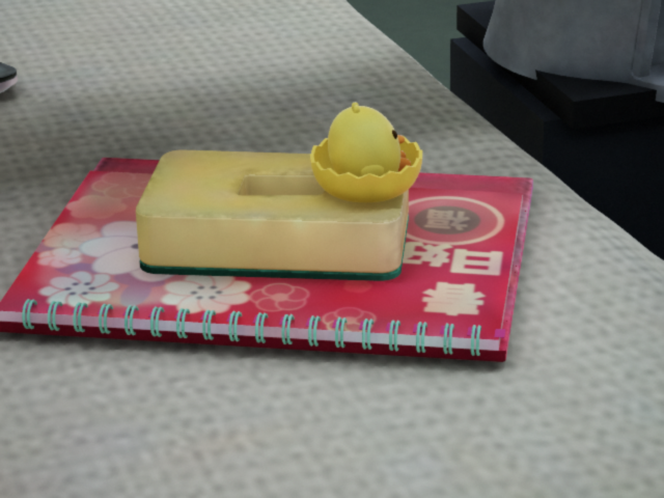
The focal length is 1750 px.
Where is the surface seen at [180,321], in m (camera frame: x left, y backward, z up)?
(0.061, -0.702, -0.029)

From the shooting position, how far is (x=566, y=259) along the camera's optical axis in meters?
0.77

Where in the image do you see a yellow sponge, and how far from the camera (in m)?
(259,212), 0.728 m

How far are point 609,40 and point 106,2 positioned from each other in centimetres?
35.1

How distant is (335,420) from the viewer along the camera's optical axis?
657 millimetres

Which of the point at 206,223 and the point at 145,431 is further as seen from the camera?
the point at 206,223

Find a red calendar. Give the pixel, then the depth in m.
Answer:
(464,306), 0.708 m

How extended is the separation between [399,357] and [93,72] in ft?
1.23

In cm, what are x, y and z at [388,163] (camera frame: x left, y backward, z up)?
(-2.4, -72.8, 3.6)

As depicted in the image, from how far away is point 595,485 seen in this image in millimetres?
614

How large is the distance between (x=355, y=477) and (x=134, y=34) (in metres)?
0.50

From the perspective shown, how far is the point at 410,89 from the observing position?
96.5 cm

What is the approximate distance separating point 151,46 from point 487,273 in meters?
0.38

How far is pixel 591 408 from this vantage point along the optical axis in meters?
0.66

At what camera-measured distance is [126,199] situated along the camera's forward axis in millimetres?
810

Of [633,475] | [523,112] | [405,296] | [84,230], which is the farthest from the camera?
[523,112]

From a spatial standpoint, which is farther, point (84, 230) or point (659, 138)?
point (659, 138)

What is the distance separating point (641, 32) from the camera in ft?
3.01

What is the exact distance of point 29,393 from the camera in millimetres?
680
